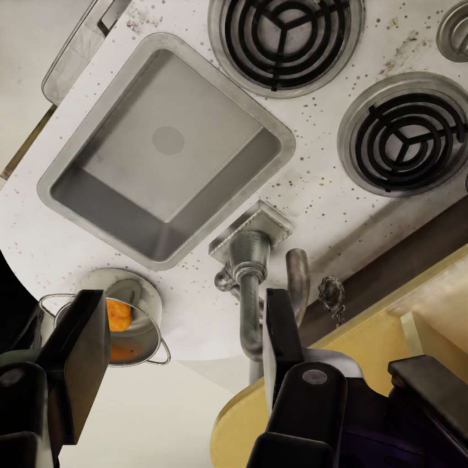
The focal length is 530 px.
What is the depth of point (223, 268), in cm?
59.2
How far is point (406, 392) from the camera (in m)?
0.092
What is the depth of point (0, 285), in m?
1.290
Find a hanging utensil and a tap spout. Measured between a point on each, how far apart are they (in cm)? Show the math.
Hanging utensil: at (331, 303), depth ~ 56.3 cm
Tap spout: at (252, 303), depth ~ 51.7 cm
Difference across the image ~ 8.6 cm
Depth difference = 56.3 - 51.7 = 4.6 cm
Total distance = sqrt(difference across the image**2 + depth difference**2) = sqrt(8.6**2 + 4.6**2) = 9.8 cm
